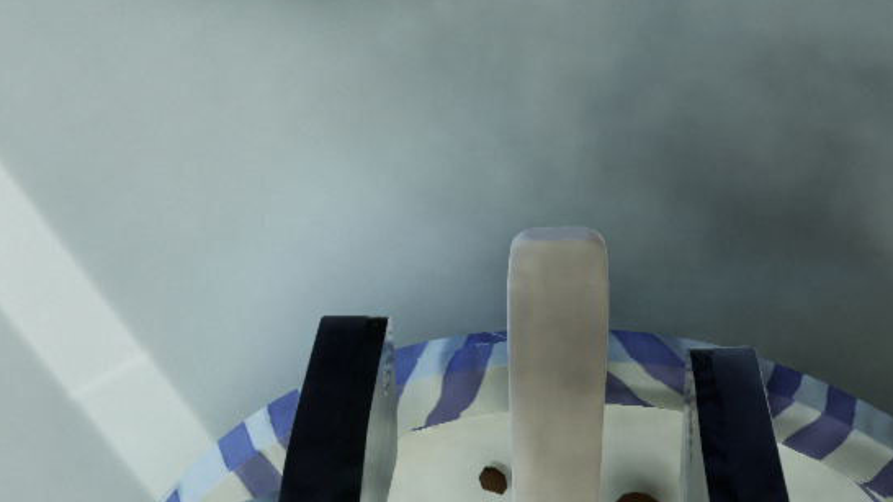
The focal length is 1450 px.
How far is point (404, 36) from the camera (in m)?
0.20
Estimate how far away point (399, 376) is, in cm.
18.0
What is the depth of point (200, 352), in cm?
22.0
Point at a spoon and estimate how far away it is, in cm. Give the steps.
Position in the image: (538, 342)
Opposite edges: (510, 409), (604, 409)
Span in pixels = 604 - 510 = 94 px
True span ~ 1.1 cm
Depth = focal length * true span / span in pixels = 1450 * 1.1 / 94 = 17.0 cm
